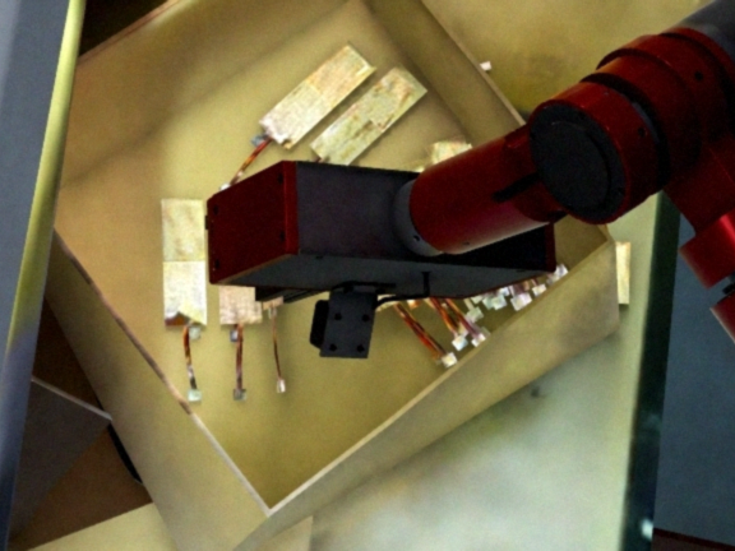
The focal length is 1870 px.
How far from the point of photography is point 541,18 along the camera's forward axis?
1102 mm

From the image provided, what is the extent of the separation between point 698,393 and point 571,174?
1.052m

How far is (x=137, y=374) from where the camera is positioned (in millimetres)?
947

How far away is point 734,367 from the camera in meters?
1.792

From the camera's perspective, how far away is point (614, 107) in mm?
753

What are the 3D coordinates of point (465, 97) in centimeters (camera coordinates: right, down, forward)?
(5.4, -9.9, 104.4)

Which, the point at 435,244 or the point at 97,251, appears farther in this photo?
the point at 97,251

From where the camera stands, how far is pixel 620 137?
74.8 cm

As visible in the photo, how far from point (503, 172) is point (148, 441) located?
0.283 m

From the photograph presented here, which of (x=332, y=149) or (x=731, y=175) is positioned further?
(x=332, y=149)

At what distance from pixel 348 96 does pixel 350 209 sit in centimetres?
21.4

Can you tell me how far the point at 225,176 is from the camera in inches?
41.23

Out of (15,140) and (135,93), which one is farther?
(135,93)

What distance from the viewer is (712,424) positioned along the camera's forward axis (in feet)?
5.834

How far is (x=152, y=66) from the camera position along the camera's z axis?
3.321ft

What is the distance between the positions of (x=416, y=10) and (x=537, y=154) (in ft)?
0.871

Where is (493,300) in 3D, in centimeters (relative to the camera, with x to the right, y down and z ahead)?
(6.9, 1.4, 102.8)
